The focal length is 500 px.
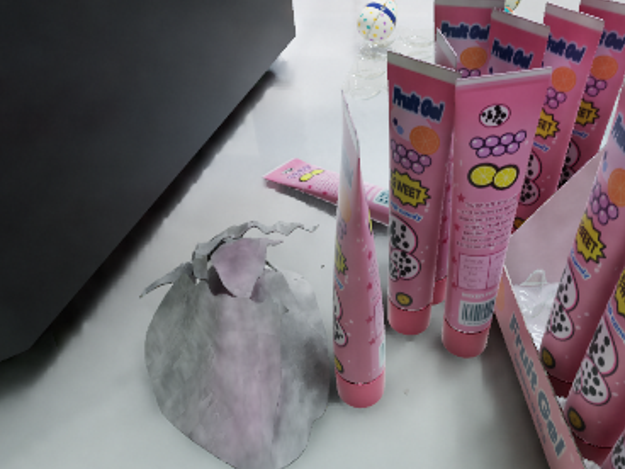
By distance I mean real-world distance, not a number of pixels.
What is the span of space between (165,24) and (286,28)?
0.263 m

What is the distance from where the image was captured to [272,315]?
24.2 centimetres

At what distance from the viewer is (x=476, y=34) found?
0.902 feet

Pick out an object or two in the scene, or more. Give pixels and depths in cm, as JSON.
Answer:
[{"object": "grey crumpled cloth", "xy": [238, 318], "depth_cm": 24.0}, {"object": "pink tube", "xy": [355, 372], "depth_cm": 23.4}]

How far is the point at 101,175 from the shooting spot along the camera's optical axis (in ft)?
0.969

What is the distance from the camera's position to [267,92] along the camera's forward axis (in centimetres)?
57.3

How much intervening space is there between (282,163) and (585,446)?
30.9 cm

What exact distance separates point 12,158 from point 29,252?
4.6 cm

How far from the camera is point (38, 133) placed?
24.9 cm

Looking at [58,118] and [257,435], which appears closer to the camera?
[257,435]

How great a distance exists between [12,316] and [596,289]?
25.7 cm

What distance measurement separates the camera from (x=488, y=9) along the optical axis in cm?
26.6

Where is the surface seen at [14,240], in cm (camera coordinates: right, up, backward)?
(-13.7, -0.3, -24.2)

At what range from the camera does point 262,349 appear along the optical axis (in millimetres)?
242

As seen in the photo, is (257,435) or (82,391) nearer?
(257,435)

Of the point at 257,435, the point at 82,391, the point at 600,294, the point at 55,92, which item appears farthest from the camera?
the point at 82,391

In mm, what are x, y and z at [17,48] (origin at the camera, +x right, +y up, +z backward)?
(-132, 84, -232)

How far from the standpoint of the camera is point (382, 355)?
0.236 meters
